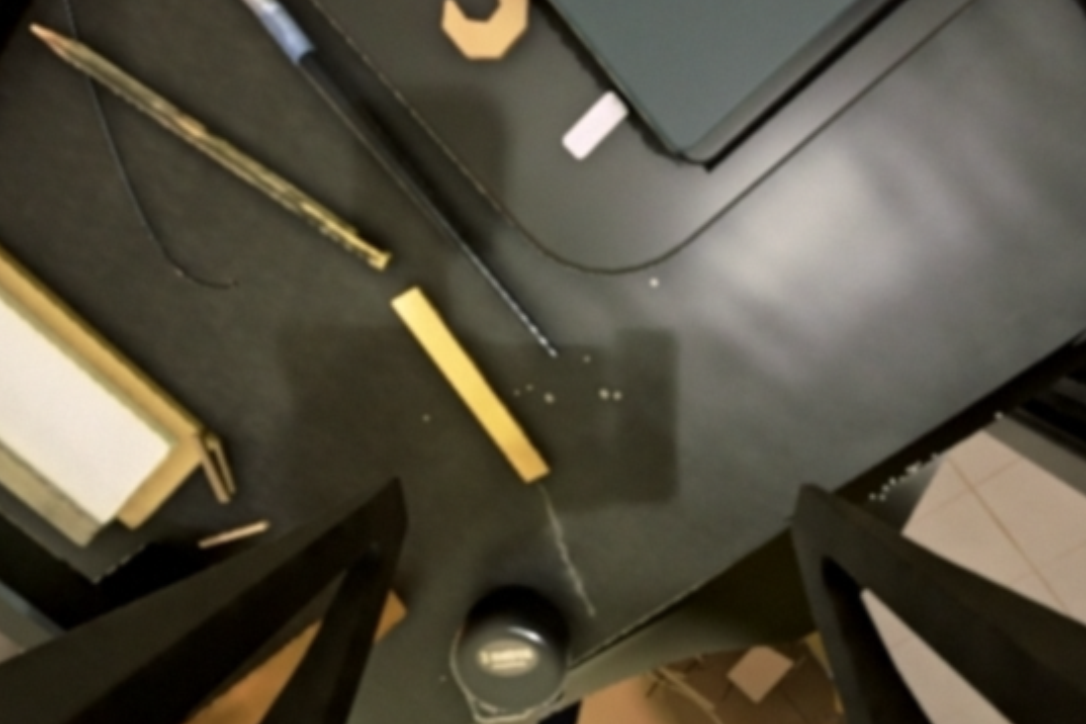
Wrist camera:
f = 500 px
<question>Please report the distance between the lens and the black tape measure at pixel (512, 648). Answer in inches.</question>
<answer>~7.9 inches</answer>
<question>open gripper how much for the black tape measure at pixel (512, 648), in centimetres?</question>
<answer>~5.0 centimetres</answer>
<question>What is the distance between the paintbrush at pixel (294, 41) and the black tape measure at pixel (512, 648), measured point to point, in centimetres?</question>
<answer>~23.1 centimetres</answer>
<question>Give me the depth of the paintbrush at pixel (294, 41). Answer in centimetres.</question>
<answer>~15.6 centimetres</answer>
